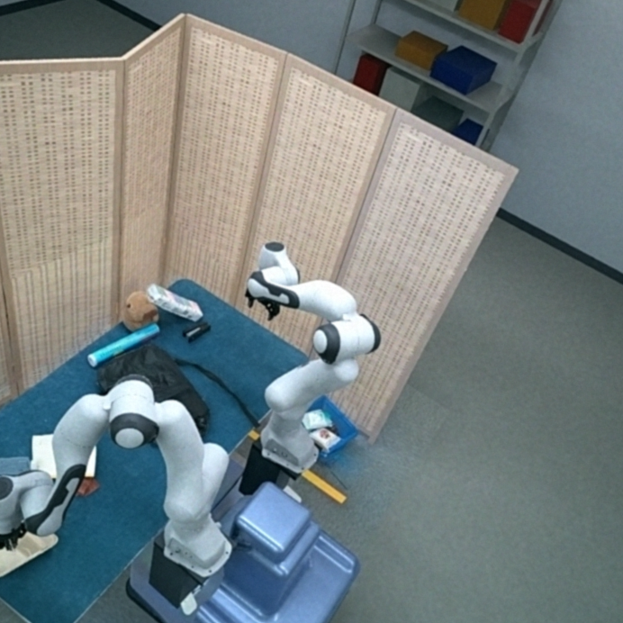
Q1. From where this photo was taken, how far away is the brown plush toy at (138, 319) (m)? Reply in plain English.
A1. I'd estimate 2.59 metres.

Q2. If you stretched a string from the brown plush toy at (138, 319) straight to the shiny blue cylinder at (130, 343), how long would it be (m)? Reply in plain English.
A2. My estimate is 0.10 metres.

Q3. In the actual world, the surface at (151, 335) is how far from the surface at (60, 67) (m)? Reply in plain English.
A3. My estimate is 1.03 metres.

